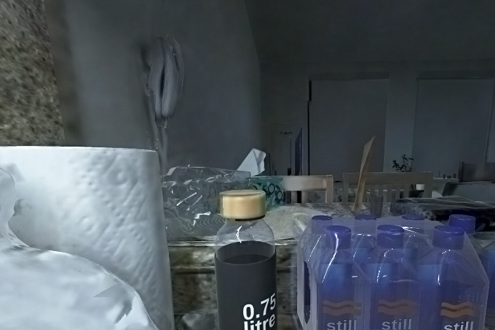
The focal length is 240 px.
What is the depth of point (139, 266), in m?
0.28
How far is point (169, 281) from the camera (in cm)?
33.2
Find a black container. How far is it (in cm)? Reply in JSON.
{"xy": [246, 320], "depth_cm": 26.1}
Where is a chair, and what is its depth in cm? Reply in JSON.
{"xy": [416, 179], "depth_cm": 118.0}
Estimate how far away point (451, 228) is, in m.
0.29
